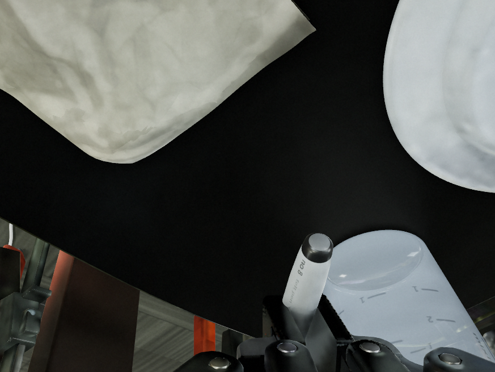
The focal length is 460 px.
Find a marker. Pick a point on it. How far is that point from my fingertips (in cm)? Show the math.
Where the fingertips would meet: at (294, 321), depth ~ 16.6 cm
Marker: at (311, 282), depth ~ 13.7 cm
Ahead = object depth - fingertip depth = 13.7 - 16.6 = -2.9 cm
Right of the fingertips ~ 0.0 cm
Down from the fingertips ~ -2.0 cm
Total distance = sqrt(ahead**2 + right**2 + down**2) = sqrt((-2.9)**2 + 0.0**2 + (-2.0)**2) = 3.5 cm
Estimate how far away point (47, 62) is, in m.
0.178
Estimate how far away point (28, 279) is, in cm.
32.6
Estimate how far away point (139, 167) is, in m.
0.231
